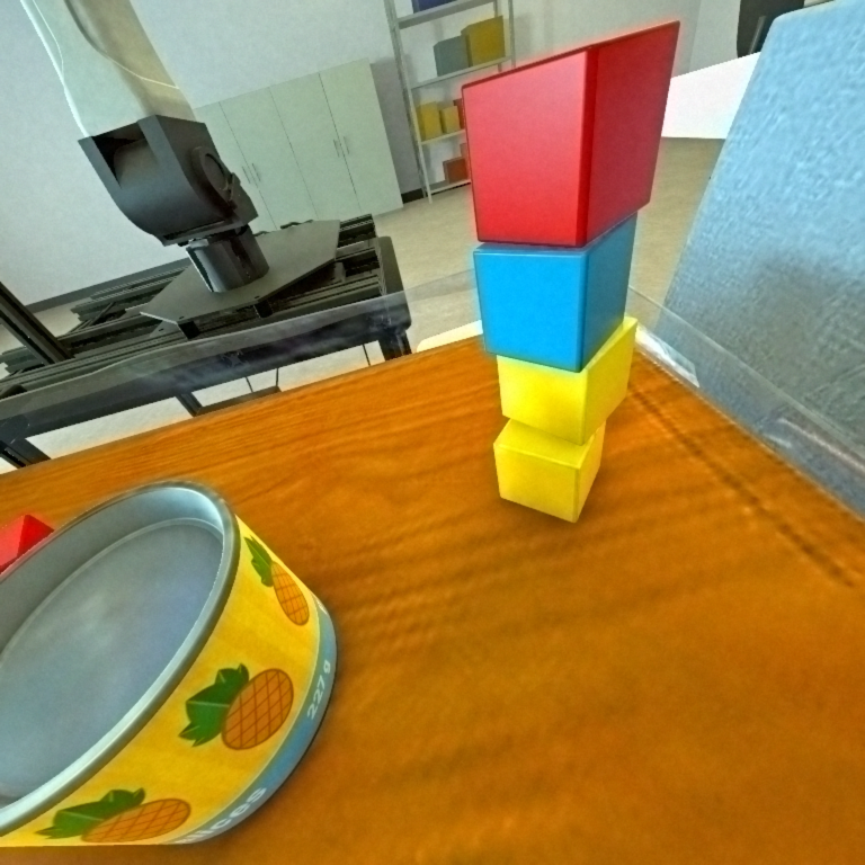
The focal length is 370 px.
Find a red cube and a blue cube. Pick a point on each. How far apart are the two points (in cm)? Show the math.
Red cube: pixel (564, 117), depth: about 6.4 cm
Blue cube: pixel (552, 284), depth: about 8.2 cm
Offset across the image: about 2.2 cm
Depth offset = 8.2 - 6.4 = 1.8 cm
Total distance = sqrt(offset across the image^2 + depth offset^2) = sqrt(2.2^2 + 1.8^2) = 2.8 cm
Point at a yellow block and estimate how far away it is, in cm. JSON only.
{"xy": [594, 393], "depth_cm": 10.4}
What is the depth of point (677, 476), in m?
0.132
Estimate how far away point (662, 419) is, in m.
0.153
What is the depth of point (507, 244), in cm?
8.8
